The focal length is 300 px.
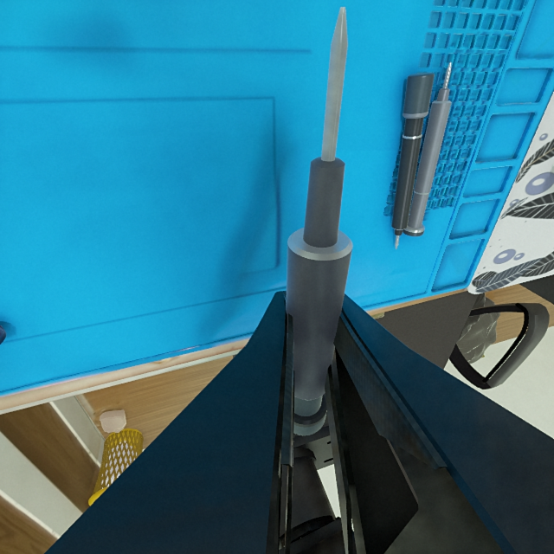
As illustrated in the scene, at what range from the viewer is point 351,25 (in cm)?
14.1

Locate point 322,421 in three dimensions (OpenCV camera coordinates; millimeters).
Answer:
(15, 47, 97)

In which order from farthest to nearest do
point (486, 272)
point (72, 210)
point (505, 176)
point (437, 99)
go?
point (486, 272) > point (505, 176) > point (437, 99) > point (72, 210)

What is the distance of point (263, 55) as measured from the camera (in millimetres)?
137

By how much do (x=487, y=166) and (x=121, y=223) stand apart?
0.791 ft

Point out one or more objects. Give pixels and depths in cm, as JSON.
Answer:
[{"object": "slim grey screwdriver", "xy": [431, 138], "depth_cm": 17.8}, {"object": "thick grey screwdriver", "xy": [308, 276], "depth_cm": 6.1}]

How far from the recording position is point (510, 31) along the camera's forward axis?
166 millimetres

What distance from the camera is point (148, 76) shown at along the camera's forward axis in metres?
0.129

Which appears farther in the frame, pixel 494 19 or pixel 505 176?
pixel 505 176

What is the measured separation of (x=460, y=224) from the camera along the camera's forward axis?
23.9 centimetres

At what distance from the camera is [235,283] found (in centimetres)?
20.0

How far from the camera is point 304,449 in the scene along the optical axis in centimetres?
30.5

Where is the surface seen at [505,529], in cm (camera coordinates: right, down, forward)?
(1.9, 2.1, 2.5)

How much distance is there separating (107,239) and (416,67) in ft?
0.620

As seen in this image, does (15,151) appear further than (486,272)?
No

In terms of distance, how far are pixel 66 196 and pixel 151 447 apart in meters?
0.151

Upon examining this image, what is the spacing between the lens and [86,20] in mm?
114

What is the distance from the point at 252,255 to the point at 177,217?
5.1cm
